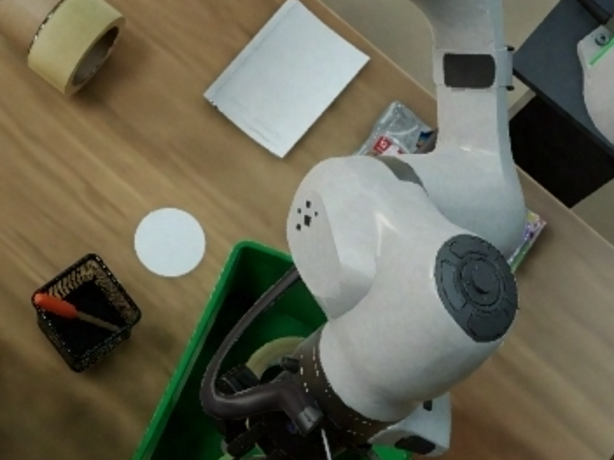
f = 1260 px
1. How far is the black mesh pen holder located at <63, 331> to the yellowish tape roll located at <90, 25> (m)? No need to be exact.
0.3 m
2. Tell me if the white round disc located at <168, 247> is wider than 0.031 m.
yep
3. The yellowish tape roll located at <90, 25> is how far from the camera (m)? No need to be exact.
1.2 m
